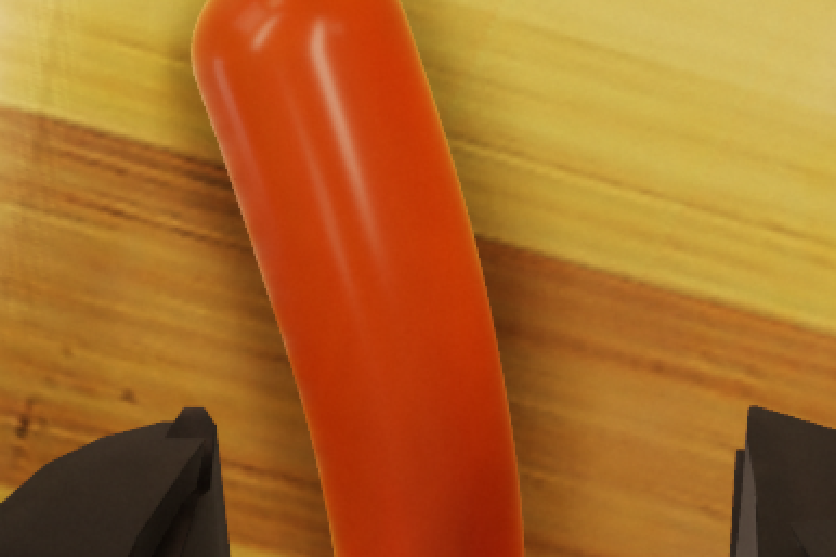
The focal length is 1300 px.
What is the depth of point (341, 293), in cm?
15.9
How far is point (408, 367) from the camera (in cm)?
16.3
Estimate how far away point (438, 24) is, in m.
0.175
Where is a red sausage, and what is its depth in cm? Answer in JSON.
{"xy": [308, 172], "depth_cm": 15.4}
